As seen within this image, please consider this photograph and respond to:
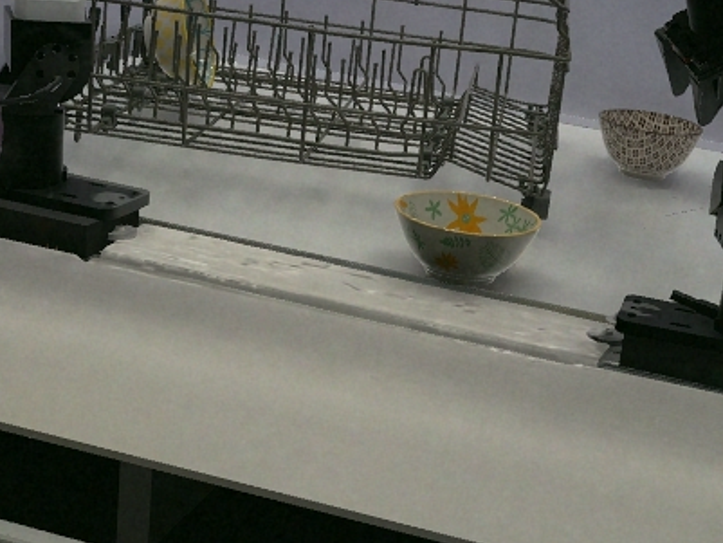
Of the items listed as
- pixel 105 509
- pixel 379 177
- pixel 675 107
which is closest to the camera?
pixel 105 509

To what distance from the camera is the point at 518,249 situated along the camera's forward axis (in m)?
1.11

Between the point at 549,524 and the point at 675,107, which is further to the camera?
the point at 675,107

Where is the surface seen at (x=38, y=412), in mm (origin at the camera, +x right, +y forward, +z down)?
(-185, 816, 81)

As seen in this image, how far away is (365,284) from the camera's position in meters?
1.11

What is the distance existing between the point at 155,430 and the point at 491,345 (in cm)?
30.6

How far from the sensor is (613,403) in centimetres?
90.7

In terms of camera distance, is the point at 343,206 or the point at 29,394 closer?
the point at 29,394

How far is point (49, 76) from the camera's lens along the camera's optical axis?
1.12m

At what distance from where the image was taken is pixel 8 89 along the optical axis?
116.8 centimetres

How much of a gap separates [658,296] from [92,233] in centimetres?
46.6

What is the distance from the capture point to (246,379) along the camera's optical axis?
888 mm

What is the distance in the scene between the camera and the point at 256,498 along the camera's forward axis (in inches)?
34.86

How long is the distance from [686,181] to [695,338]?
60.9cm

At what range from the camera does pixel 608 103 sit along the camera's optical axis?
1.79 meters

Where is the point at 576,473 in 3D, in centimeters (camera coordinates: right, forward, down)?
(12.4, 80.6, 11.7)

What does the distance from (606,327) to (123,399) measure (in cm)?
39.8

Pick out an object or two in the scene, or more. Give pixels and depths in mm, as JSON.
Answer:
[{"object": "brown patterned bowl", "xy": [626, 134], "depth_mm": 1507}, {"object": "grey metal dish rack", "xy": [536, 119], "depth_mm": 1577}]
